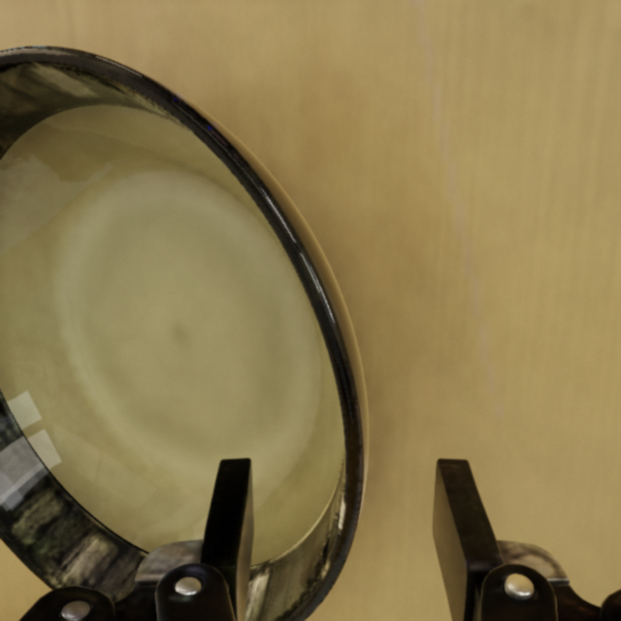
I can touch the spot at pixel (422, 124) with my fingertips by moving 2 centimeters right, 8 centimeters up and 7 centimeters forward.
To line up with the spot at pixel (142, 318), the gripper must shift left.
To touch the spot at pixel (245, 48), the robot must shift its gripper 3 centimeters left, 9 centimeters up and 10 centimeters forward.
